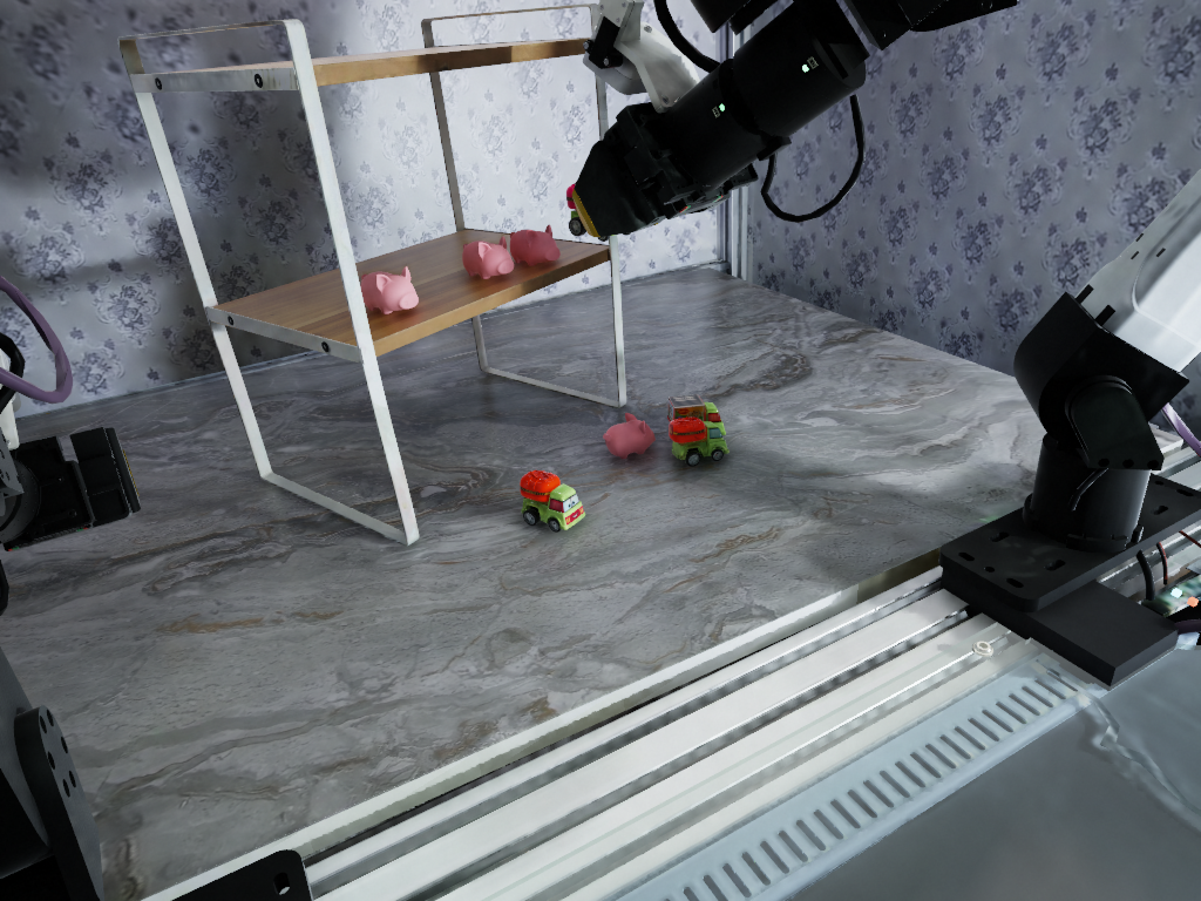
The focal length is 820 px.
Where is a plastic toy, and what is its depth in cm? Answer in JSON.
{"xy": [554, 510], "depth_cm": 62.2}
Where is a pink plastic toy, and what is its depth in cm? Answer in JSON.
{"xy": [487, 261], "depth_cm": 67.1}
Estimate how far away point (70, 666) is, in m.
0.528
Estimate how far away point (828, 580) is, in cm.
55.6
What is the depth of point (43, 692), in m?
0.508
